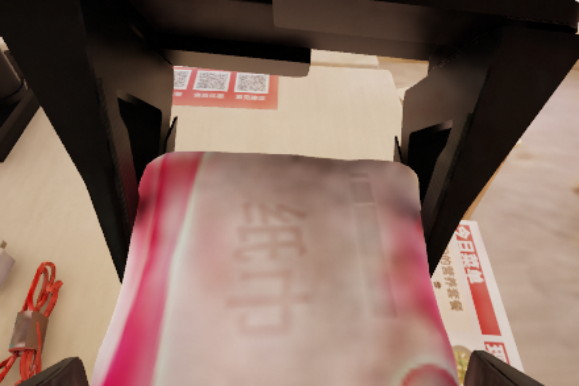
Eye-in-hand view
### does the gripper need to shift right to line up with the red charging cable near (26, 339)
no

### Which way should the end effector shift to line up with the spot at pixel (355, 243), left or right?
right

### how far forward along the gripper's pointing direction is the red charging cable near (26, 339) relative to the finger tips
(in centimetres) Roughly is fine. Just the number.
17

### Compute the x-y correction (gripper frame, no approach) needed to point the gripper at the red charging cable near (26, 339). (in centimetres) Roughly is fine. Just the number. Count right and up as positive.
[-21, -13]

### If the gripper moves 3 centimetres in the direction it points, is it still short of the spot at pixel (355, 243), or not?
no

